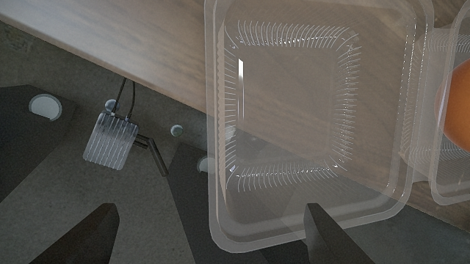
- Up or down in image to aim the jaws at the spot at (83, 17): up
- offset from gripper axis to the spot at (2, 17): left 9.4 cm and up 6.1 cm
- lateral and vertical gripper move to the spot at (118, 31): left 4.9 cm and up 5.3 cm
